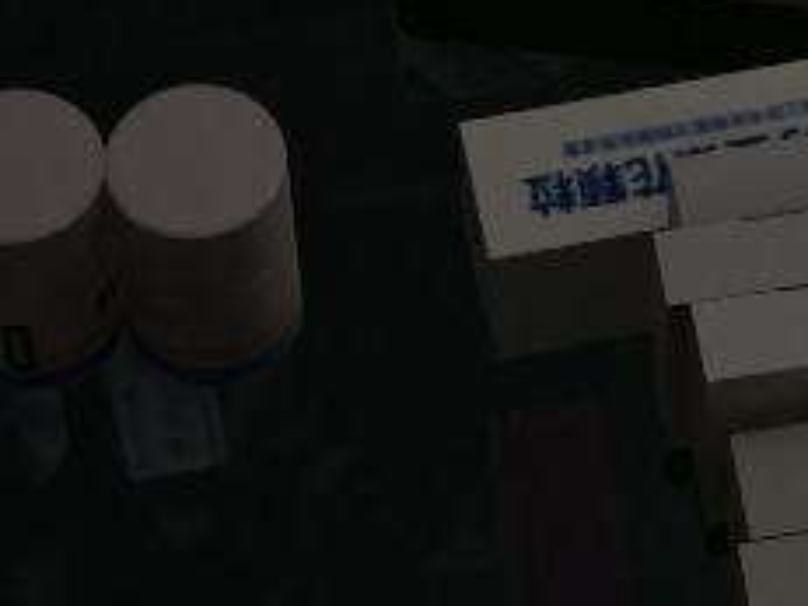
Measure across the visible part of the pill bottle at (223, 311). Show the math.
Actual size ≈ 4.0 cm
Endpoints: (126, 325), (300, 301)
Size in pixels = √((300 - 126)² + (325 - 301)²) = 176 px
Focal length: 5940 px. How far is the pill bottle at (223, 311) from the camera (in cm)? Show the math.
Depth = focal length × actual size / size in pixels = 5940 × 4.0 / 176 = 135.0 cm
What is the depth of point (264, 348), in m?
1.345
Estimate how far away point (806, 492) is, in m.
1.272
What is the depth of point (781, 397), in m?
1.278
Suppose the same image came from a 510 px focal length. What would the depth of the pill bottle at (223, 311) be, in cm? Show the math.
Depth = focal length × actual size / size in pixels = 510 × 4.0 / 176 = 11.6 cm
